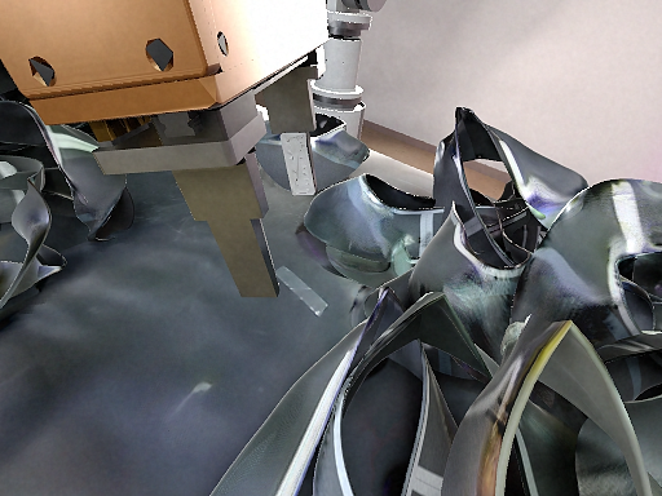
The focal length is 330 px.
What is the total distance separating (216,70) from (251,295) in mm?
92

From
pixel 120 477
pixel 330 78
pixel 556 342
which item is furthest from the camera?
pixel 330 78

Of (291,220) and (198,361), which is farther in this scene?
(291,220)

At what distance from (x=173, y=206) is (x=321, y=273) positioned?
220mm

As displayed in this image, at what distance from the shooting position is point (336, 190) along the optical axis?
1.268 ft

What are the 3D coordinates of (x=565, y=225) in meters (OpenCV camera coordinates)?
(0.177, -0.017, 0.250)

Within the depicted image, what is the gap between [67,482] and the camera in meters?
0.189

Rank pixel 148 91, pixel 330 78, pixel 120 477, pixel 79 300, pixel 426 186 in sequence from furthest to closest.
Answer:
pixel 330 78, pixel 426 186, pixel 79 300, pixel 120 477, pixel 148 91

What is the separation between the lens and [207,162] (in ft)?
0.262

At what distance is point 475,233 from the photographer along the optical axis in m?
0.325

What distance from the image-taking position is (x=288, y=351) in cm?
27.4

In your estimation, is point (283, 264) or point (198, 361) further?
point (283, 264)

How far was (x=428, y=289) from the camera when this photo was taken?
251mm

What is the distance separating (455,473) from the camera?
132 millimetres

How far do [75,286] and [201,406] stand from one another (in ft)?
0.583

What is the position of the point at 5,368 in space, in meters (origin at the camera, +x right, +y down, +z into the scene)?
(-0.232, 0.086, 0.237)

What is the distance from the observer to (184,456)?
0.206 m

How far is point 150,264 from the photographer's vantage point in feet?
1.109

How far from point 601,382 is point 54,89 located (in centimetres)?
15.6

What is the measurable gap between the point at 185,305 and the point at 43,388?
10.8 cm

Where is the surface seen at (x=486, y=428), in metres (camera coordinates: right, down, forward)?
(0.049, 0.057, 0.105)

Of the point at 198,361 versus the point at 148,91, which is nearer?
the point at 148,91

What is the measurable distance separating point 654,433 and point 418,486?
115 millimetres
